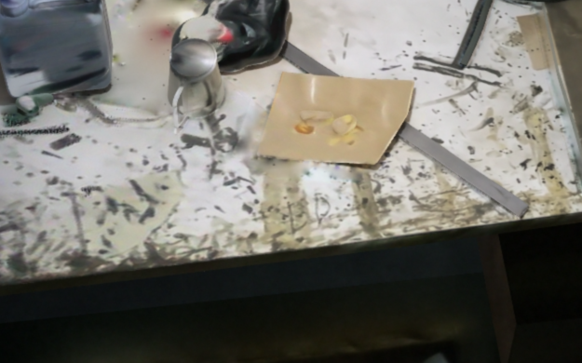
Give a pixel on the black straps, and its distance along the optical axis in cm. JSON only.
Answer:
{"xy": [463, 60], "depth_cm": 272.0}

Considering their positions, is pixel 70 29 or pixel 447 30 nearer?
pixel 70 29

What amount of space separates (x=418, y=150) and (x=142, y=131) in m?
0.477

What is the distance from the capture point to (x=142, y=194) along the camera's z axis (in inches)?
102.60

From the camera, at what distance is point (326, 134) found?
265.4 cm

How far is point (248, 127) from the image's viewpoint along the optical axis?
2.673 m

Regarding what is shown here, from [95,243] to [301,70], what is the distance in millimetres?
486

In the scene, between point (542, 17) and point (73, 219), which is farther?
point (542, 17)

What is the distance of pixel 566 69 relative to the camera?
8.839 feet

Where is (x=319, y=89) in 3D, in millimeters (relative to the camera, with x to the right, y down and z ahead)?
(50, -160, 2703)

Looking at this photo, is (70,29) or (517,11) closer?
(70,29)

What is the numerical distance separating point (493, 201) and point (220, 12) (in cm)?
57.9

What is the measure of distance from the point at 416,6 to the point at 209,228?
583 mm

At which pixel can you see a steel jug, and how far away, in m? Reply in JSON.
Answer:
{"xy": [201, 69], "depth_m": 2.618}

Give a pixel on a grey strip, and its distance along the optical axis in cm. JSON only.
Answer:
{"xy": [451, 159], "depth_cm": 262.1}

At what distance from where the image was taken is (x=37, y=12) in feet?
8.415

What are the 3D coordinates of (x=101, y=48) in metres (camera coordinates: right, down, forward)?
(-0.322, -0.225, 2.617)

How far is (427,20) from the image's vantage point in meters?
2.784

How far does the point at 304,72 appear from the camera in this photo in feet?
8.958

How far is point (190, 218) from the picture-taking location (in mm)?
2580
